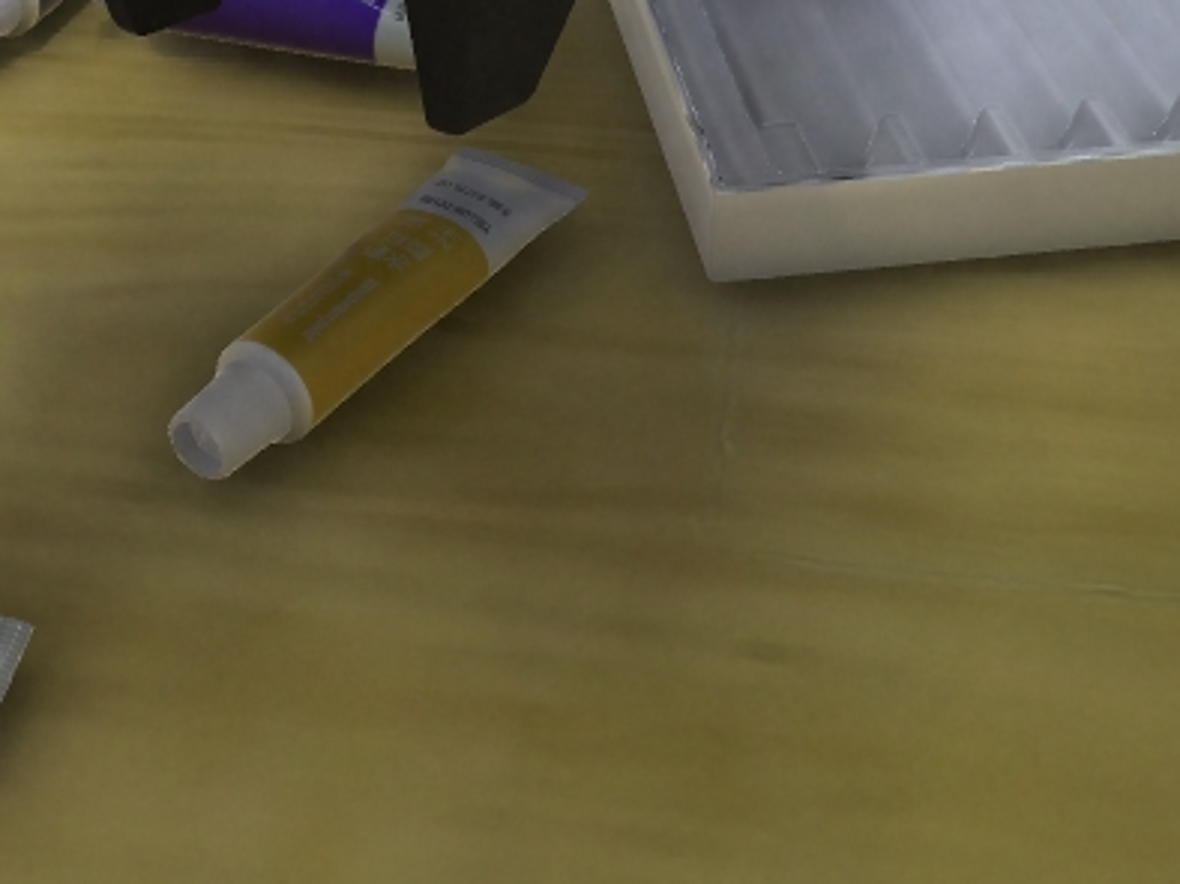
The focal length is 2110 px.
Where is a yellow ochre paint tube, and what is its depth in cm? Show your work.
Pixel: (414, 277)
Opposite edges: (362, 234), (437, 322)
Size in pixels = √((437 − 362)² + (322 − 234)²) = 116 px
Actual size ≈ 1.3 cm
Depth = focal length × actual size / size in pixels = 2110 × 1.3 / 116 = 23.6 cm
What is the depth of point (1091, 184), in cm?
25.0
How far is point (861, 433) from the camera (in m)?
0.232
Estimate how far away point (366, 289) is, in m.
0.234
